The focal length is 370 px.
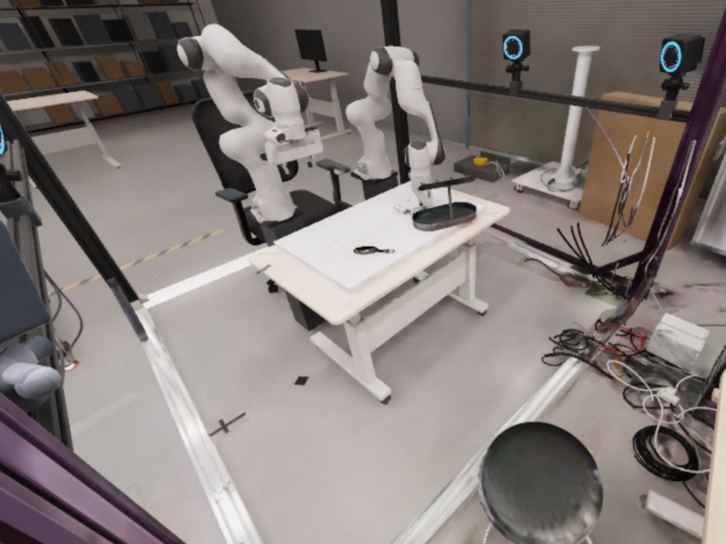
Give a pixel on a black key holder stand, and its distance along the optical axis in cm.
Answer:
[443,213], 164.6 cm

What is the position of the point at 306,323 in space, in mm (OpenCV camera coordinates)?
(-243, 273, 2094)

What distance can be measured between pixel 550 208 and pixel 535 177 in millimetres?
434

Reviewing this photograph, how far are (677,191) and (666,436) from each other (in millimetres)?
1064

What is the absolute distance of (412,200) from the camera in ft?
5.927

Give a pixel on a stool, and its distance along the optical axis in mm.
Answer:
[548,485], 816 mm

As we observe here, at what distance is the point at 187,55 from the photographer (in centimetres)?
150.9

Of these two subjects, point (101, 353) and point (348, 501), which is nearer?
point (348, 501)

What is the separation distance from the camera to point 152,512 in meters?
1.512

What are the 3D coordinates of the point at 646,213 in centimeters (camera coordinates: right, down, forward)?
(192.9, -40.4, 214.8)

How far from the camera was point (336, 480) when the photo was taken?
1428mm

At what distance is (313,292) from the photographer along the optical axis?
1365 millimetres

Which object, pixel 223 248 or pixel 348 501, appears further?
pixel 223 248

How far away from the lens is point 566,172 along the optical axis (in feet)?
9.521

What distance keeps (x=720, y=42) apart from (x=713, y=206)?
1.042 metres

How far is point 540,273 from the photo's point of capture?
7.072 feet

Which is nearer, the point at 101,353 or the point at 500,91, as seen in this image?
the point at 500,91

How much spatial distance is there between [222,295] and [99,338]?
614 mm

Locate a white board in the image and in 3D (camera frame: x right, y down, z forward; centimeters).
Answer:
(326, 240), at (-11.0, -13.2, 161.3)

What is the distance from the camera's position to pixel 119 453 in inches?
68.91
